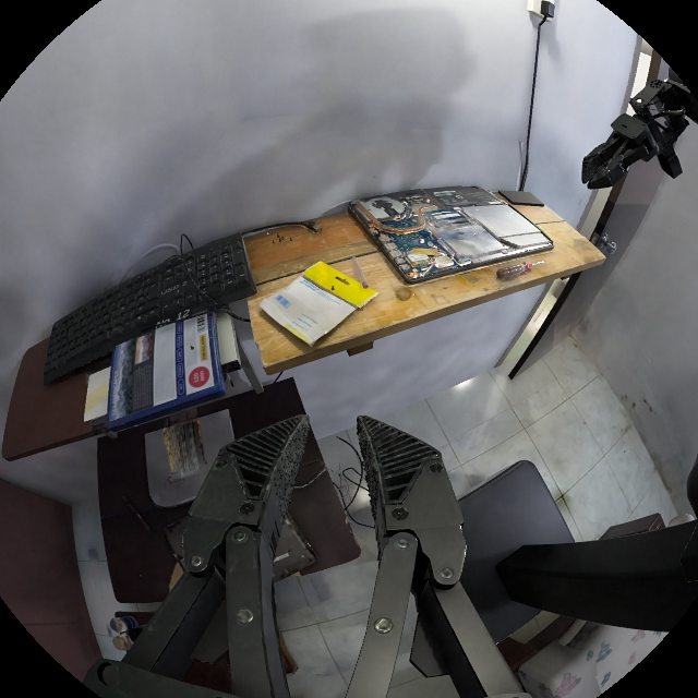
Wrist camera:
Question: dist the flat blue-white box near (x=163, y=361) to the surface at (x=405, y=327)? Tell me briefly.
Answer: 0.310 m or so.

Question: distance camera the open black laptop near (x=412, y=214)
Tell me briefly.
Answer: The depth is 0.463 m.

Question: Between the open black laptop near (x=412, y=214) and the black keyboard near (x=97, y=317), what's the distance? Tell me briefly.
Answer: approx 0.563 m

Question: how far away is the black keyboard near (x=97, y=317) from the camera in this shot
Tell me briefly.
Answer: 0.360 m.

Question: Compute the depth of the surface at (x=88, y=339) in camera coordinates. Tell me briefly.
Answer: It's about 0.342 m away.

